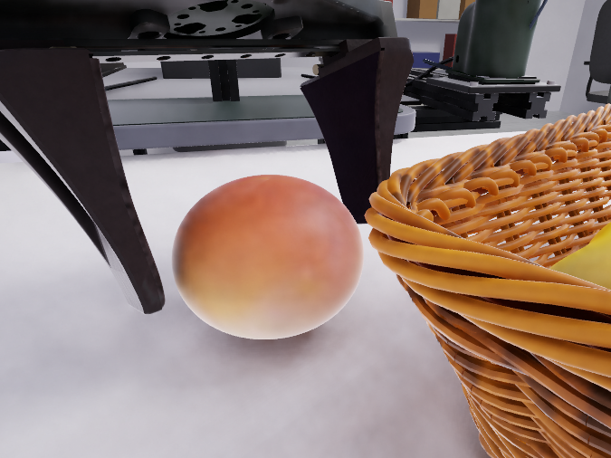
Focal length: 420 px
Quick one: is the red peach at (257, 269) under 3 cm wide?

No.

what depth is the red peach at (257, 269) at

Somewhere near 12.2 cm.

